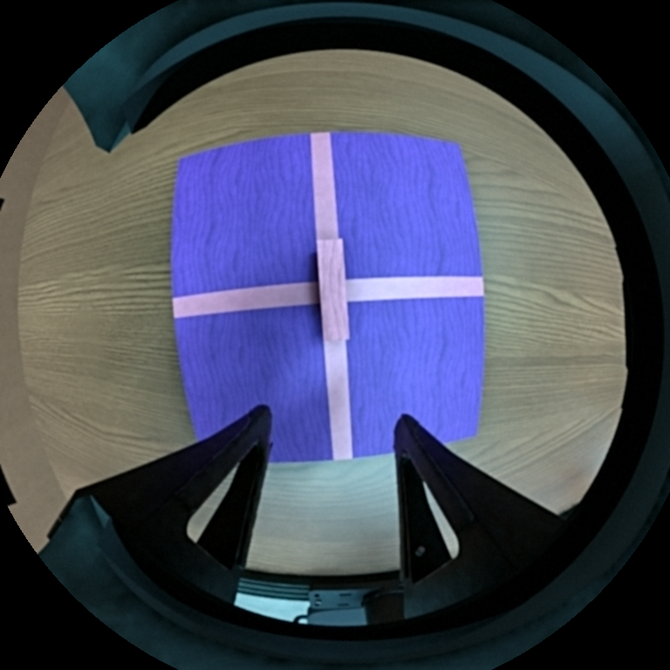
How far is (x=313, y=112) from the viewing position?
162 mm

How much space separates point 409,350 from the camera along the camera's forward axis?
6.68 inches

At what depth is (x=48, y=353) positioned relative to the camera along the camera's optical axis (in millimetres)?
171

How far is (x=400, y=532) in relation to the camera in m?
0.068

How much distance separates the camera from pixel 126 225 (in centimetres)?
16.5

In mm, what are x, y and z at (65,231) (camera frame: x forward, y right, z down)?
(157, -311, -119)

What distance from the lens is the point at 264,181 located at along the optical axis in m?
0.151

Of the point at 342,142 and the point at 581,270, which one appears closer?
the point at 342,142

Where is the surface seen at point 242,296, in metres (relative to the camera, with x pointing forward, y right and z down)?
(0.160, -0.061, -0.026)

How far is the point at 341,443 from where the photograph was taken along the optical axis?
17.6cm

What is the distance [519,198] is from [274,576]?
0.511 meters

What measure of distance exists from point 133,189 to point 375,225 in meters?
0.229

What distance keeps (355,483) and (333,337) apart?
14.9 centimetres

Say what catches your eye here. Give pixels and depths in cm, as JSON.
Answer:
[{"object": "lid", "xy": [364, 248], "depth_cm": 16.0}]

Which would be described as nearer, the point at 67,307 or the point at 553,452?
the point at 67,307

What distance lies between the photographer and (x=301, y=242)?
0.158 metres

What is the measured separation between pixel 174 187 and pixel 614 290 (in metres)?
0.542

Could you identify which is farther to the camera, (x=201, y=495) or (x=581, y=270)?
(x=581, y=270)
